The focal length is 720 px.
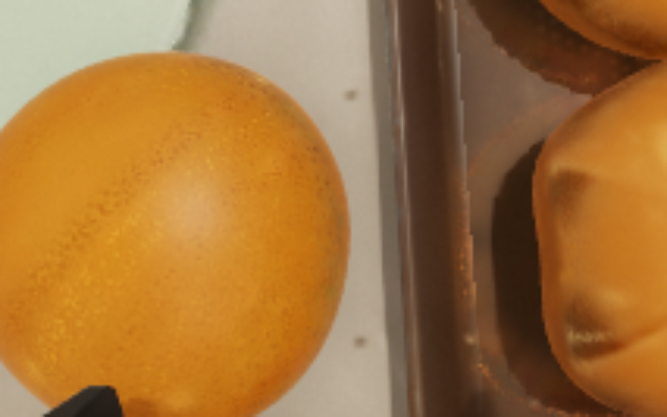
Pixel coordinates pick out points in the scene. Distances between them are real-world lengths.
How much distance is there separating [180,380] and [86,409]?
0.292 feet

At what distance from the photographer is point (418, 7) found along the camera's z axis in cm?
20.7

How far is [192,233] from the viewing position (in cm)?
17.4

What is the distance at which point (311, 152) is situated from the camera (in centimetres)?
19.2

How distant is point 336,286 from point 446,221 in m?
0.04

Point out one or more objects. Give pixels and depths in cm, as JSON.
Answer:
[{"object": "unscored orange bun", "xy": [136, 239], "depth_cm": 17.3}]

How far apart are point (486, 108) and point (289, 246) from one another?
7.6 centimetres

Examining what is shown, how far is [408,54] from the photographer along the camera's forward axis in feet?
0.67

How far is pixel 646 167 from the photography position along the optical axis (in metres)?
0.15

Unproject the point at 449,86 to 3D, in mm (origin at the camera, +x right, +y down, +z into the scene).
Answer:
(36, -38, 217)

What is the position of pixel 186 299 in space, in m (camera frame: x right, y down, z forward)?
(-0.030, 0.019, 0.175)

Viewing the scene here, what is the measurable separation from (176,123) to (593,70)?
0.395 ft

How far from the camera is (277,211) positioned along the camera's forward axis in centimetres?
18.0

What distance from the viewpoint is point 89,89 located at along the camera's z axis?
0.19 meters

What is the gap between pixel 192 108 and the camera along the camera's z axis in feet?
0.60
